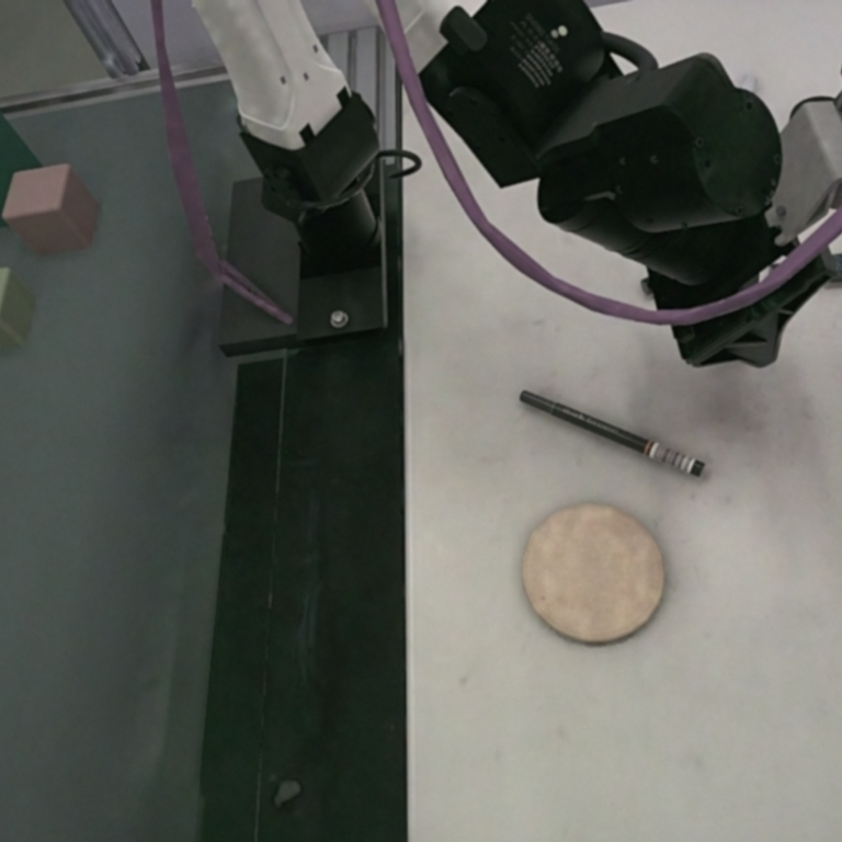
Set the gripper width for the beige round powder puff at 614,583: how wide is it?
about 9.2 cm

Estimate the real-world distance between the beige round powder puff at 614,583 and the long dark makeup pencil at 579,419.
about 12.5 cm

